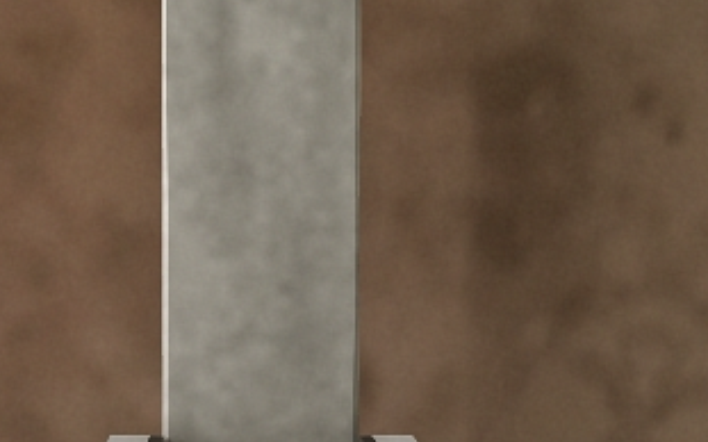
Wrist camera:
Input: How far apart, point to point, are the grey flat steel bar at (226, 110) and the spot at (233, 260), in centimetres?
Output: about 1.9 cm
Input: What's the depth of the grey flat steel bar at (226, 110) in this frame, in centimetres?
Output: about 10.9 cm
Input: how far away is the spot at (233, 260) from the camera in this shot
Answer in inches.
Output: about 4.3 in
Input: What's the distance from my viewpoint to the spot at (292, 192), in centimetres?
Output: about 11.1 cm
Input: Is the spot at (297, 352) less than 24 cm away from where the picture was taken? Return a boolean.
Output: true
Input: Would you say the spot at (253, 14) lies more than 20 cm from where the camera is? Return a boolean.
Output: false
